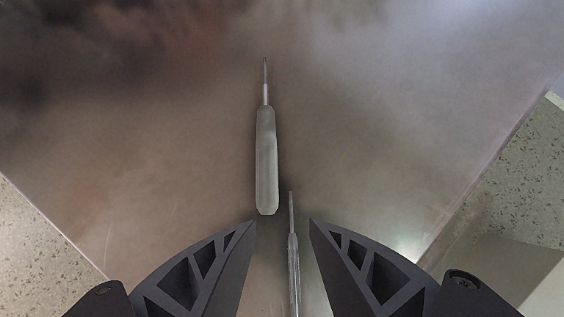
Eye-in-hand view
The horizontal and vertical correction to target the grey screwdriver @ (264, 147) is 10mm to the left and 44mm up.
For point (21, 153) versus point (424, 240), the item nearer the tool tip is point (424, 240).
For the TCP to aim directly at point (49, 10), the required in-plane correction is 160mm to the left and 133mm up.
